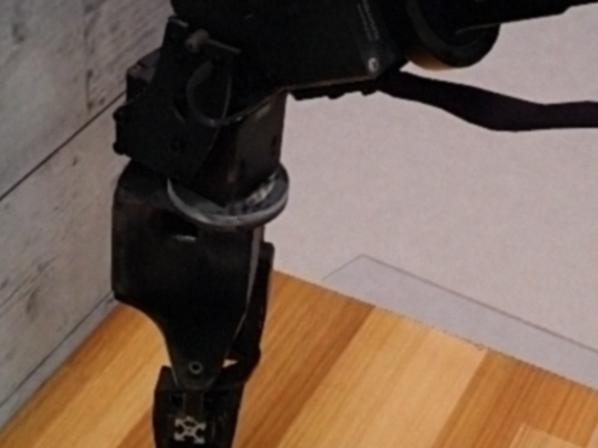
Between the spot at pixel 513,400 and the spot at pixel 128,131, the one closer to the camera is the spot at pixel 128,131.
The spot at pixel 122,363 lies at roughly 645 mm from the camera.
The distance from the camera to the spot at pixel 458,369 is 656 mm.
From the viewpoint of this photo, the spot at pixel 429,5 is 353 mm away.
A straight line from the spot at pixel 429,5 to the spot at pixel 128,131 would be 125 mm long.
